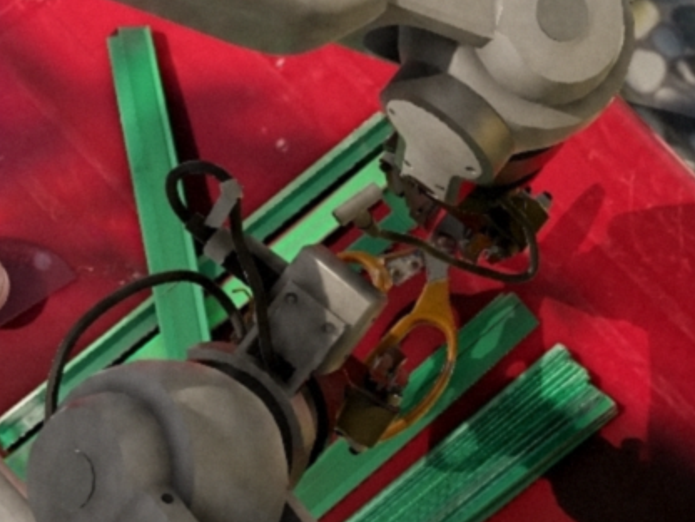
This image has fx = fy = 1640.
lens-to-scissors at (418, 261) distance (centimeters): 95
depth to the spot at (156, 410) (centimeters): 62
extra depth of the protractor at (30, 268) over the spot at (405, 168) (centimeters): 28
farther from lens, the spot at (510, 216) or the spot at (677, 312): spot at (677, 312)
